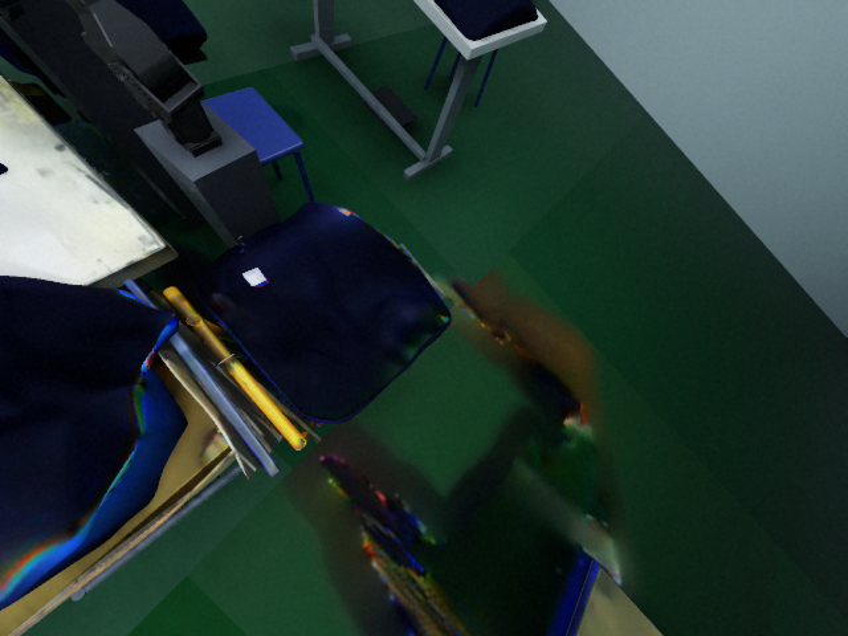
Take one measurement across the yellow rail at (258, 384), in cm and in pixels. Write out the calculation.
Real size ≈ 40.5 cm
Edge pixels: (166, 289), (309, 437)
Size in the image = √((309 − 166)² + (437 − 289)²) = 206 px
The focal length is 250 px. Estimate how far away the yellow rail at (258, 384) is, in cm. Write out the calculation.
Distance = focal length × real size / size in the image = 250 × 40.5 / 206 = 49.2 cm
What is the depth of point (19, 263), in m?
0.374
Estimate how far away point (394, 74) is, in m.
1.707
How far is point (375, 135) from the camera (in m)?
1.525
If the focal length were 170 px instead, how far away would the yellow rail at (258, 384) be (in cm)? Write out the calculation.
Distance = focal length × real size / size in the image = 170 × 40.5 / 206 = 33.4 cm
